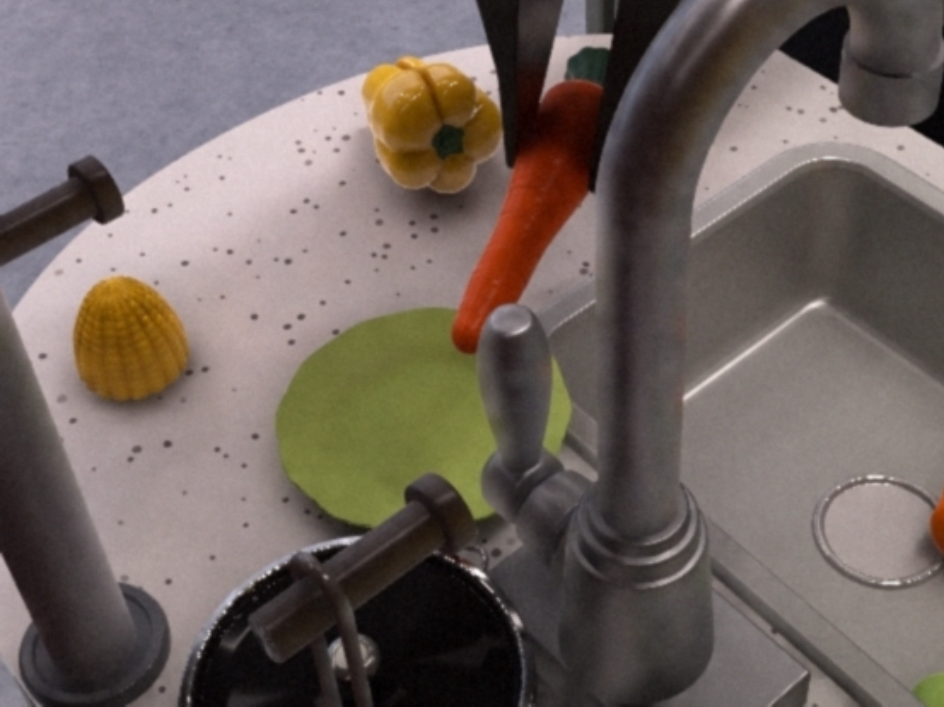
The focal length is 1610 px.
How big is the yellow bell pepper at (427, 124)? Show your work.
Actual size ≈ 5.9 cm
Edge pixels: (373, 70), (475, 172)
Apparent size = √((475 − 373)² + (172 − 70)²) = 144 px
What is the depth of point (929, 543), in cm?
58.7
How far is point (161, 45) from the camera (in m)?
1.634
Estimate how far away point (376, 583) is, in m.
0.201
